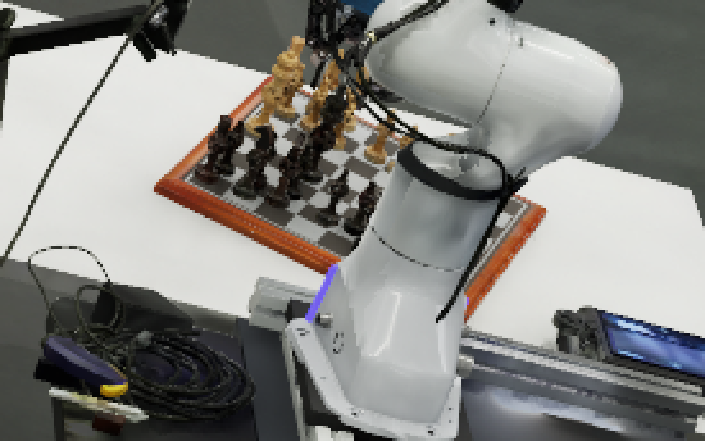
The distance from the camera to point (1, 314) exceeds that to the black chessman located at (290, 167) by 1.1 meters.
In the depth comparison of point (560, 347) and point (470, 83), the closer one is point (470, 83).
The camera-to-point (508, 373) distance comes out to 3.8 meters.
